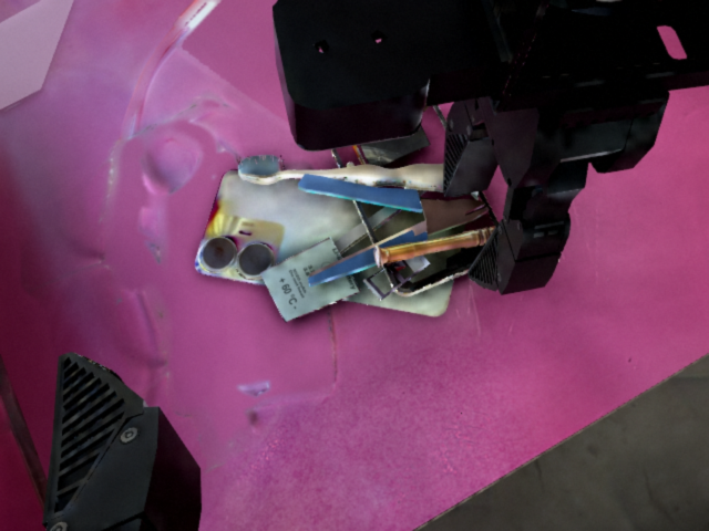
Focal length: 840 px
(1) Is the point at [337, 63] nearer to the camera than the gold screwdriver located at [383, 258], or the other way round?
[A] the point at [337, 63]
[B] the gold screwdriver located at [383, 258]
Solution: A
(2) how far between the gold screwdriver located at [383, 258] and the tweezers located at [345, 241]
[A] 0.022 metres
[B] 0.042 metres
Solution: B
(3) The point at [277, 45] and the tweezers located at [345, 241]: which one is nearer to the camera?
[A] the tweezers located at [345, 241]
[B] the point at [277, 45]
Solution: B
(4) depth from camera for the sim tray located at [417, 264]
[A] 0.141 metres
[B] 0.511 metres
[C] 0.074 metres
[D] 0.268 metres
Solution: B
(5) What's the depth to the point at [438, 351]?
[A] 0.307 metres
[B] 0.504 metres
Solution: B
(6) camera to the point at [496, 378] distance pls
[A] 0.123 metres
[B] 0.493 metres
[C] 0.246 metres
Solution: B
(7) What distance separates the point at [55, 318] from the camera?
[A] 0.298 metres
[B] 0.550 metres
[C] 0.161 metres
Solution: B
